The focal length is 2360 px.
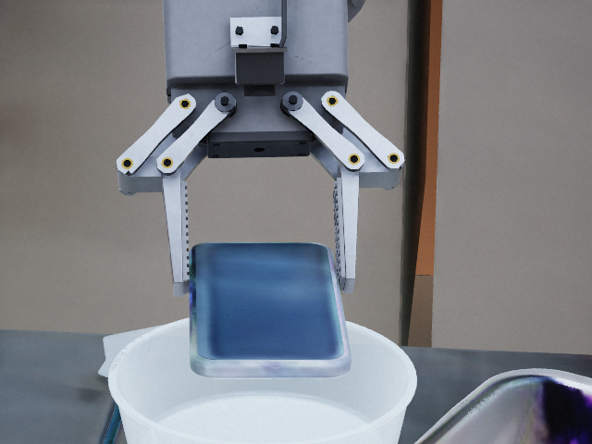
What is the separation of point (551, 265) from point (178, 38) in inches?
50.65

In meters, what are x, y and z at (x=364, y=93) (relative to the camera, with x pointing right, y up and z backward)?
(0.072, 0.133, -2.451)

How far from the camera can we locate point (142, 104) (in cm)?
247.8

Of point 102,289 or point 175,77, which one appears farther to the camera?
point 102,289

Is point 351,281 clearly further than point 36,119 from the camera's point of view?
No

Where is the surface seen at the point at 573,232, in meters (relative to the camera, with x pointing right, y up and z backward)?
(0.285, -0.011, -2.427)

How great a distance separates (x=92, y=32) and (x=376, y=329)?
0.445 metres

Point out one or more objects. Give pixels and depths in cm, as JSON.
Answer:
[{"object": "dark blue phone", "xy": [266, 322], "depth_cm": 113.3}]

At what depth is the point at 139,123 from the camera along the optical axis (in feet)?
8.158

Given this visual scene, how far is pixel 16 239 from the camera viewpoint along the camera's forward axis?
2.552 m

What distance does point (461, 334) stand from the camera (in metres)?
2.483

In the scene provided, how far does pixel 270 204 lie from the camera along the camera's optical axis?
250.9cm

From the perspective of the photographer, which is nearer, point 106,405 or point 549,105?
point 106,405

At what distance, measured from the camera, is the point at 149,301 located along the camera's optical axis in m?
2.566

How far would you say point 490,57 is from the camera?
7.749 ft

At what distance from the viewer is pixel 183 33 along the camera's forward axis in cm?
120.7

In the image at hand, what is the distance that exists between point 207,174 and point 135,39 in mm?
166

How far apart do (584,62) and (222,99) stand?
1.207 m
